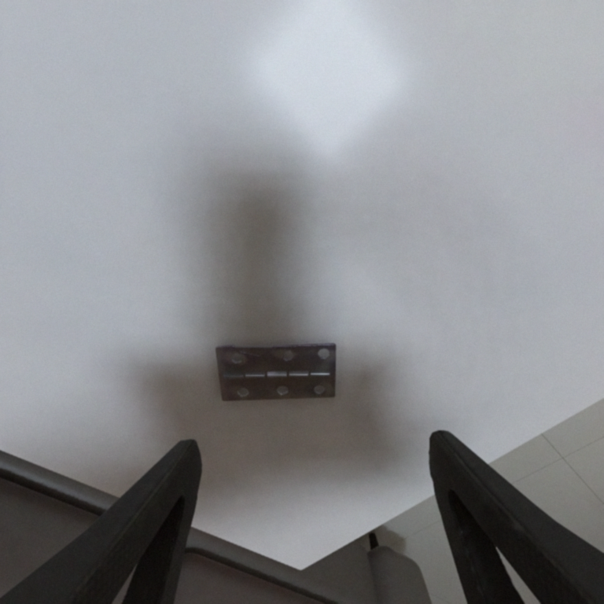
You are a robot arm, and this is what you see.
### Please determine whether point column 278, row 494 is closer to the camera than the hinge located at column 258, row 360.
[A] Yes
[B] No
[B]

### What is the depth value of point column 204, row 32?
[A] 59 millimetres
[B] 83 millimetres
[B]

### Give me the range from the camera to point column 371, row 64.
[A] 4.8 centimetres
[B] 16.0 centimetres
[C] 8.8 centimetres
[C]

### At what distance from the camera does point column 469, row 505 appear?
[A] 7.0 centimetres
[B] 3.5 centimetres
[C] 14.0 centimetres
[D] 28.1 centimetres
[A]

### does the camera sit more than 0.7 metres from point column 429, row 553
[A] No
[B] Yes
[B]

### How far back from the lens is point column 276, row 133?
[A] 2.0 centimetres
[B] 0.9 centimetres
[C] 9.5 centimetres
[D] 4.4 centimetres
[C]

